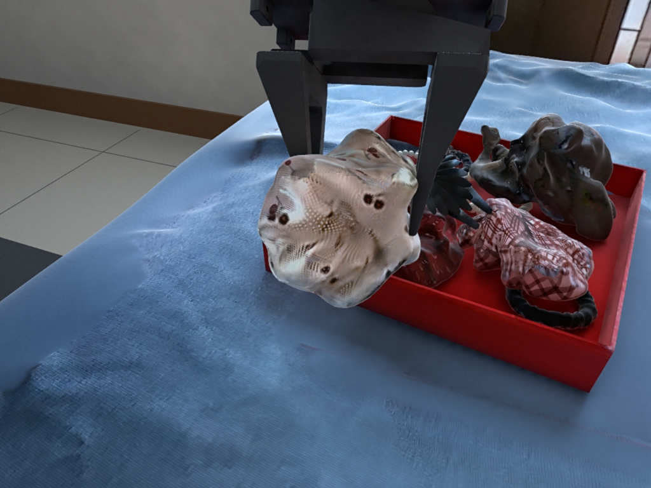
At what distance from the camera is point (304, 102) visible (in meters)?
0.195

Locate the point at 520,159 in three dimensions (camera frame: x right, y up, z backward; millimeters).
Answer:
(158, 68, -378)

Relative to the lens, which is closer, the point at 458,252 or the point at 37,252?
the point at 458,252

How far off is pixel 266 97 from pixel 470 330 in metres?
1.297

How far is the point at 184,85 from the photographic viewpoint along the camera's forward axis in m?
1.539

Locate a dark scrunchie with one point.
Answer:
[577,191]

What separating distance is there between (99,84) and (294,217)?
1.782 meters

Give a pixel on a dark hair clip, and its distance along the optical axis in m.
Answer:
(454, 190), 0.329 m

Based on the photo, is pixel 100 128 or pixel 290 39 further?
pixel 100 128

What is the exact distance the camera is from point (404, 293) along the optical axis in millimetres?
301

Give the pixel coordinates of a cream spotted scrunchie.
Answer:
(330, 235)

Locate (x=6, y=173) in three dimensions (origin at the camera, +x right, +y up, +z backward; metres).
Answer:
(-0.988, 0.219, -1.443)

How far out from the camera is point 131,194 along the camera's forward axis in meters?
1.337

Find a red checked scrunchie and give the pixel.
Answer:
(531, 257)

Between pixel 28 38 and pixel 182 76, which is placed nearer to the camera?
pixel 182 76

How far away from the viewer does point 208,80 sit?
4.897ft

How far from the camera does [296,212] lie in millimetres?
182

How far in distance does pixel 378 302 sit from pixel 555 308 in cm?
12.2

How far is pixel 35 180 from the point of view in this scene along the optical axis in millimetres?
1405

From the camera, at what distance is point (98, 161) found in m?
1.500
